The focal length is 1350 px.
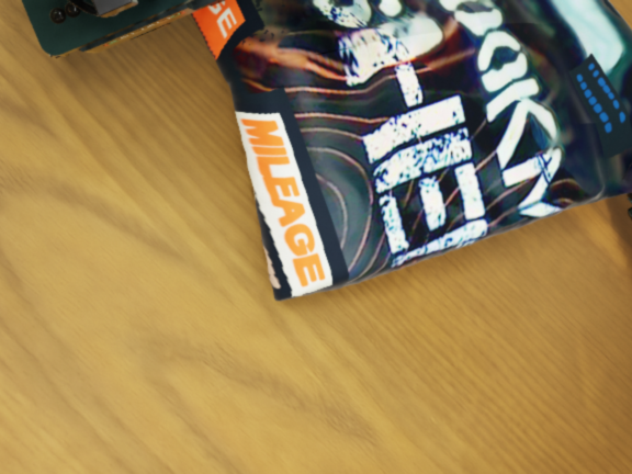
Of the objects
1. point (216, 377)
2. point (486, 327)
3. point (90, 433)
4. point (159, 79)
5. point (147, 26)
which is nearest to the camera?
point (147, 26)

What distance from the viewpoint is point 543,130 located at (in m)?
0.619

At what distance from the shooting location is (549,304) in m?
0.686

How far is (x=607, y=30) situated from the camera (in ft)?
2.185

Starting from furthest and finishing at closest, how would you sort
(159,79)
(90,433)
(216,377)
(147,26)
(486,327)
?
(486,327) > (159,79) > (216,377) > (90,433) > (147,26)

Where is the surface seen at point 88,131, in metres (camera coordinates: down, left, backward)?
(-0.046, 0.100, -0.593)

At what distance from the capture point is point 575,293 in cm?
69.7

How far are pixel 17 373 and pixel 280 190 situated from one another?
5.24 inches

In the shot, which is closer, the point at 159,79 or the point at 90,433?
the point at 90,433

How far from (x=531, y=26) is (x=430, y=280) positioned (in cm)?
13.0

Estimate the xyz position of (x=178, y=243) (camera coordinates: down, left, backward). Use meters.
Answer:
(0.003, 0.061, -0.595)

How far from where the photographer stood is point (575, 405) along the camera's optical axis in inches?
26.40

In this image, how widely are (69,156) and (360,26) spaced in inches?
5.42

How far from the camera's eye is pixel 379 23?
23.44 inches

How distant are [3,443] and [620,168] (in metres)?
0.319

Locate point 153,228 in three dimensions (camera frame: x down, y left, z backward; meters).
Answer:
(-0.004, 0.071, -0.591)

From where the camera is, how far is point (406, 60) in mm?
587

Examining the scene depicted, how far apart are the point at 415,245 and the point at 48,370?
16.7 cm

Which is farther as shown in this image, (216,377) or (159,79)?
(159,79)

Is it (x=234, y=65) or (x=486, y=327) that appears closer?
(x=234, y=65)

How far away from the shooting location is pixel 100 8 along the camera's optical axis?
0.446 metres

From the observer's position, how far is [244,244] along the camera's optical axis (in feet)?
2.005

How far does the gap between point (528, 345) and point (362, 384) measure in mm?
101
